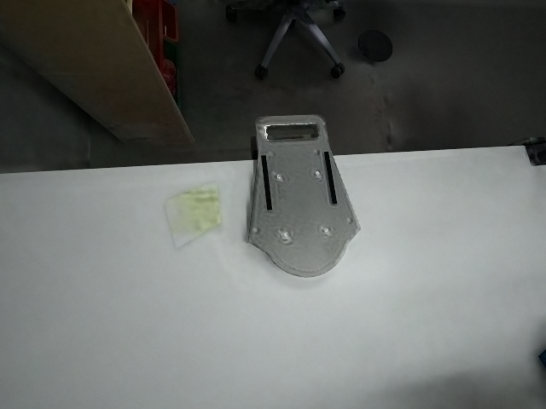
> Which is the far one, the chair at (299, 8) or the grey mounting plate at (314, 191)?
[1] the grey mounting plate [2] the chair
[2] the chair
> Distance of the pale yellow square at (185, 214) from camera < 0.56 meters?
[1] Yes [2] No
[1] Yes
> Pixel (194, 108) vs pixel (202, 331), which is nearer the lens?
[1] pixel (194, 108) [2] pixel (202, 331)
[2] pixel (202, 331)
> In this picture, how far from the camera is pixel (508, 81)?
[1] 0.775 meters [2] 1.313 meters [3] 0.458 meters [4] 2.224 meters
[2] 1.313 meters
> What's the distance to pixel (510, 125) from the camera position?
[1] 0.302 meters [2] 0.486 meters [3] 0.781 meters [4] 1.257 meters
[4] 1.257 meters
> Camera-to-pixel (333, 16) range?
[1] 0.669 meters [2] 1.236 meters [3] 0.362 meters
[2] 1.236 meters
